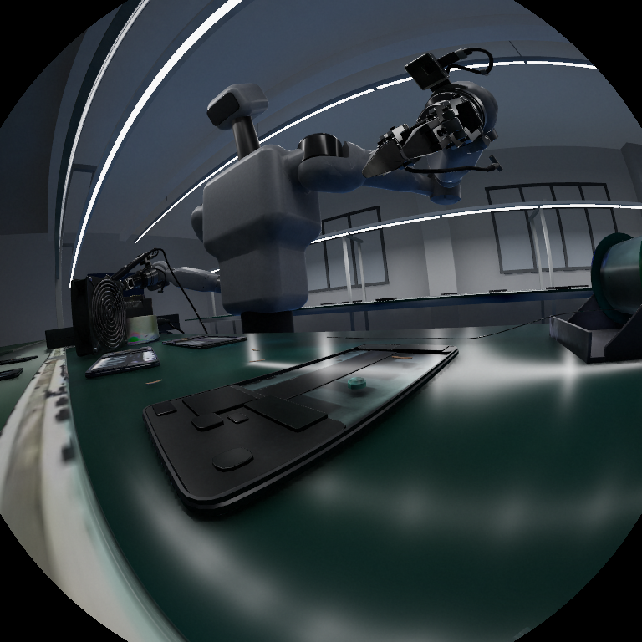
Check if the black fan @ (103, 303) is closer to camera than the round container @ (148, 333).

Yes

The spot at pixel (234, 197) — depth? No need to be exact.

20 in

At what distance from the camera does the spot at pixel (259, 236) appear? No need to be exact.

20 in

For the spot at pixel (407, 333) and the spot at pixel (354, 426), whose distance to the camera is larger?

The spot at pixel (407, 333)

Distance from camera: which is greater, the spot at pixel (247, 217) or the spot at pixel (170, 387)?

The spot at pixel (247, 217)

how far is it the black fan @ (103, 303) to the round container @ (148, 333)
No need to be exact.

5 in

